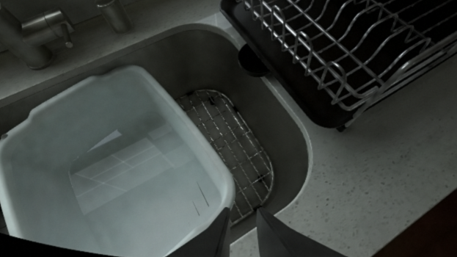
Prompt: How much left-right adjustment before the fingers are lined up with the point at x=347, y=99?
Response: right by 16.5 cm

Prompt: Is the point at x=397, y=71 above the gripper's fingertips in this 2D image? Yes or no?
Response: yes

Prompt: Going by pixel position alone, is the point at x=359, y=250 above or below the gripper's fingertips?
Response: below

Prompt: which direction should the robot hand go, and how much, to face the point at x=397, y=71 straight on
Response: right by 15.7 cm, up by 2.5 cm

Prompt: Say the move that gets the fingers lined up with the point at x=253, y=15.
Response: right by 2.7 cm, up by 5.9 cm

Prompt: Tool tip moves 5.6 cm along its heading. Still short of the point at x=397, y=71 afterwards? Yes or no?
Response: yes

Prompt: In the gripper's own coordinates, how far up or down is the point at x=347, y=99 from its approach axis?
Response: down by 5.0 cm

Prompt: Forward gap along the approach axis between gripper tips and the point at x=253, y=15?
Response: 29.2 cm

